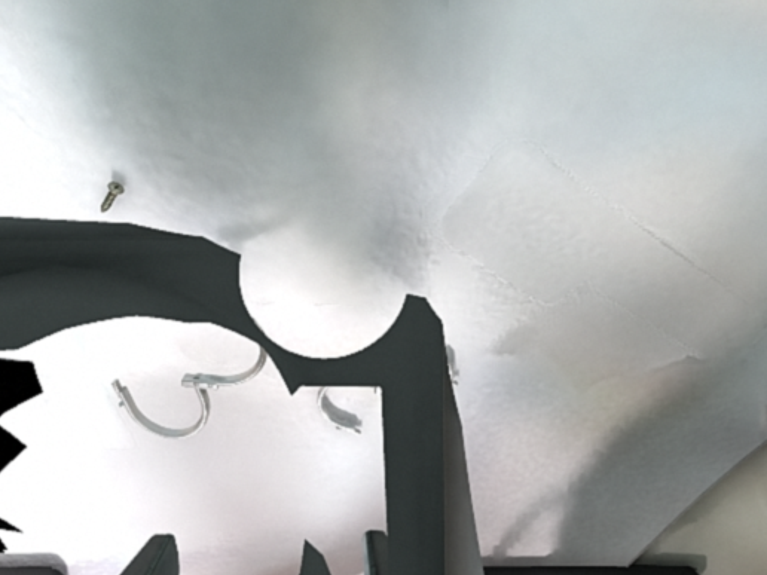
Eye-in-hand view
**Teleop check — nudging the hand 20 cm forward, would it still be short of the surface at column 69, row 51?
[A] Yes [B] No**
B

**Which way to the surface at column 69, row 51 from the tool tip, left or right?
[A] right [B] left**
B

